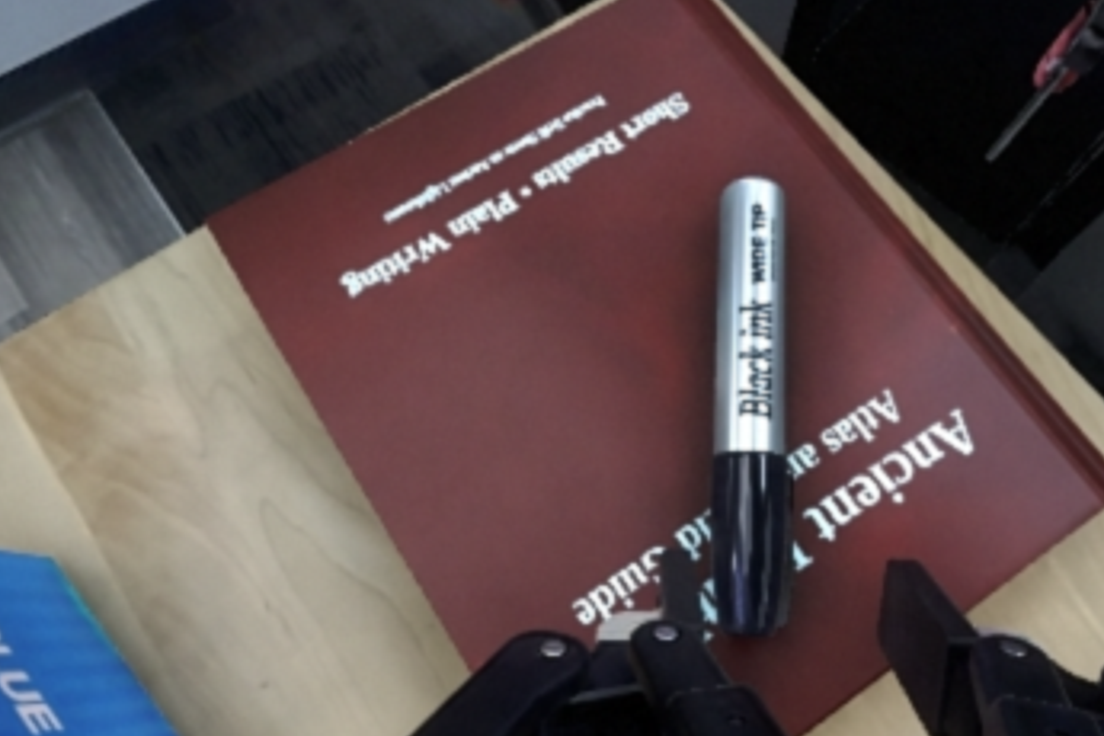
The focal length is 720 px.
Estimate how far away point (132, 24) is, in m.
1.29
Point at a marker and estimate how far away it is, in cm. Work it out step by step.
Location: (763, 350)
Edge pixels: (717, 315), (783, 315)
Size in the image = 783 - 717 = 66 px
True size ~ 2.0 cm
Distance = focal length * true size / size in the image = 720 * 2.0 / 66 = 21.8 cm
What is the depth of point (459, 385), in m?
0.23
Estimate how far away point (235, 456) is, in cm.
25.8
